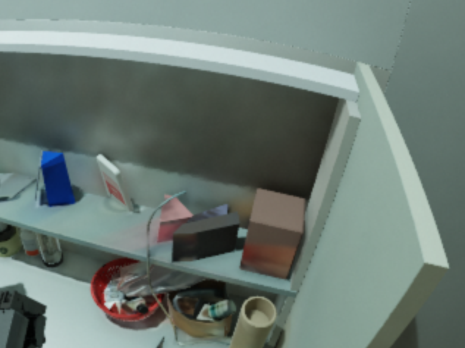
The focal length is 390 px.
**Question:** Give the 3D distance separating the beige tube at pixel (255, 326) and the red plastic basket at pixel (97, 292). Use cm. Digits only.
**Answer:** 40.3

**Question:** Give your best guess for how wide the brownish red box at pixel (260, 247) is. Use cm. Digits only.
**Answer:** 9.4

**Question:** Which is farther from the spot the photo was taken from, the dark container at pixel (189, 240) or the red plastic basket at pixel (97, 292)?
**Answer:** red plastic basket

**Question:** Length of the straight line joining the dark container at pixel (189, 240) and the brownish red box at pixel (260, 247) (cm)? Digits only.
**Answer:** 12.8

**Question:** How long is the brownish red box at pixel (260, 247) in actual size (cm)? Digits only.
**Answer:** 15.8

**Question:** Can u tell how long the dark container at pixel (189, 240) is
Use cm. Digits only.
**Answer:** 12.6

